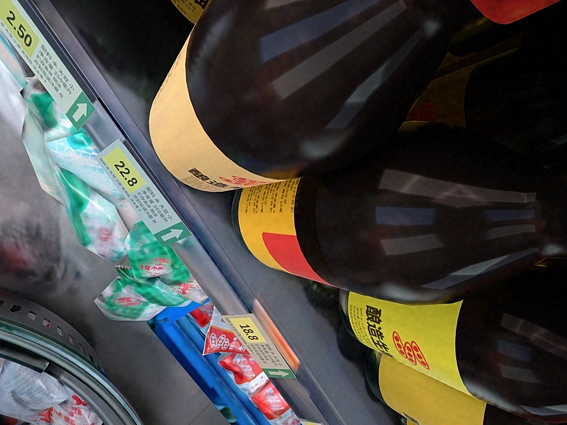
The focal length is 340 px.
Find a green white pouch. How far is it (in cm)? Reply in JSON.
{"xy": [103, 226], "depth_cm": 43.5}
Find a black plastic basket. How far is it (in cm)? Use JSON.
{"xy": [79, 367], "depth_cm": 32.0}
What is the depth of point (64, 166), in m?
0.405
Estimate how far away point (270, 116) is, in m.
0.139
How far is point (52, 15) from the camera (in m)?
0.269
